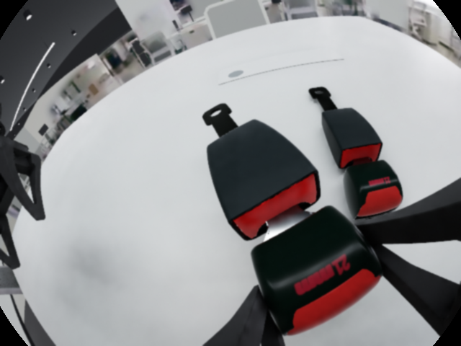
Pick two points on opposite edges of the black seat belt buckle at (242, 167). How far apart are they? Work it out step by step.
True size ≈ 4.6 cm
Opposite edges: (213, 185), (289, 140)
Apparent size = √((289 − 213)² + (185 − 140)²) = 88 px
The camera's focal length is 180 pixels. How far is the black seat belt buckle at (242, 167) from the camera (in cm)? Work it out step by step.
Depth = focal length × true size ÷ apparent size = 180 × 4.6 ÷ 88 = 9.4 cm
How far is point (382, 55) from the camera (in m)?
0.271
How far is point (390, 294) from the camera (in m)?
0.084
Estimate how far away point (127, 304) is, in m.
0.151
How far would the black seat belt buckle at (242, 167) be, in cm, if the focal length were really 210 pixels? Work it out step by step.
Depth = focal length × true size ÷ apparent size = 210 × 4.6 ÷ 88 = 11.0 cm
